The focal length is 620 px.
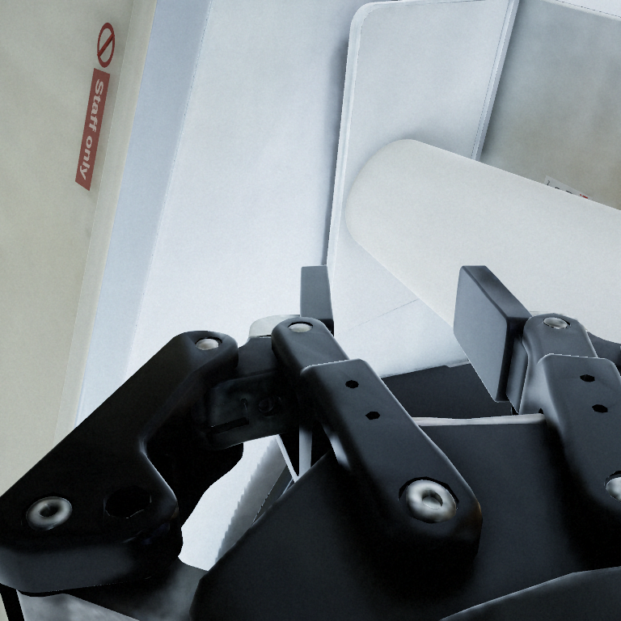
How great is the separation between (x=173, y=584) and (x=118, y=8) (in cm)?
32.3

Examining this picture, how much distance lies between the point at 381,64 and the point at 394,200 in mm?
59

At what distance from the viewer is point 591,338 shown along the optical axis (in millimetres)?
133

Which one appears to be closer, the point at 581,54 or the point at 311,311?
the point at 311,311

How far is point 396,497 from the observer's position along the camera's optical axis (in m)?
0.074

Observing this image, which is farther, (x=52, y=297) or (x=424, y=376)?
(x=424, y=376)

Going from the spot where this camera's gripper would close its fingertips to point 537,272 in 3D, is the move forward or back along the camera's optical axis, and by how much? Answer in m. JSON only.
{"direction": "forward", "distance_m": 0.050}

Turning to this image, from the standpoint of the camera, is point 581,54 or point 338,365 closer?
point 338,365

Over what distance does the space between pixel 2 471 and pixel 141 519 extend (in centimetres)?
53.4

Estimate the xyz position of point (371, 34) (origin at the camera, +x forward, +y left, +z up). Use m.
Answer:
(0.260, -0.026, 0.116)

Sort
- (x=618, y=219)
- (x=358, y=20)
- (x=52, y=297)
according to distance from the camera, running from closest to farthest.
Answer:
(x=618, y=219)
(x=358, y=20)
(x=52, y=297)

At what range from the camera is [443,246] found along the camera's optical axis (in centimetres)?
25.5

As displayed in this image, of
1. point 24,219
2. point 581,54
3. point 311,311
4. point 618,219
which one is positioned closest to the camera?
point 311,311

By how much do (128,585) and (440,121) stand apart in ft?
0.932

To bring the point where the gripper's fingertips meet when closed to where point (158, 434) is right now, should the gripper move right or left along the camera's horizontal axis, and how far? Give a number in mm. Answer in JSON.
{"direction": "left", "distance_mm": 46}

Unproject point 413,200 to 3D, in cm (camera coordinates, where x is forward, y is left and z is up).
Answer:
(27.0, -4.5, 4.8)

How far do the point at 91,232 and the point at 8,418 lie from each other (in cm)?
23.6

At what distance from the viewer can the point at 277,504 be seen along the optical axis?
85mm

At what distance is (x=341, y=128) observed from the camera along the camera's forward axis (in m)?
0.285

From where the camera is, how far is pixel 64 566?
7.5cm

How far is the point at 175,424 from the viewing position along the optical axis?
102 mm

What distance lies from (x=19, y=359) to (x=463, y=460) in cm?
46.5

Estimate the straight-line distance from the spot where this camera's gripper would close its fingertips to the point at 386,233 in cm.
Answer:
11.4

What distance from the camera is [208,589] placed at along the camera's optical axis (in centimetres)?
7.1

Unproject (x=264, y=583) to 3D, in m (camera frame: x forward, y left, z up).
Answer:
(0.071, 0.005, -0.031)

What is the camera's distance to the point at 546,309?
0.218 meters

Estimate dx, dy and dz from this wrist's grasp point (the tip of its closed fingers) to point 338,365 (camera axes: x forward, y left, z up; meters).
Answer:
(-0.070, 0.018, -0.013)
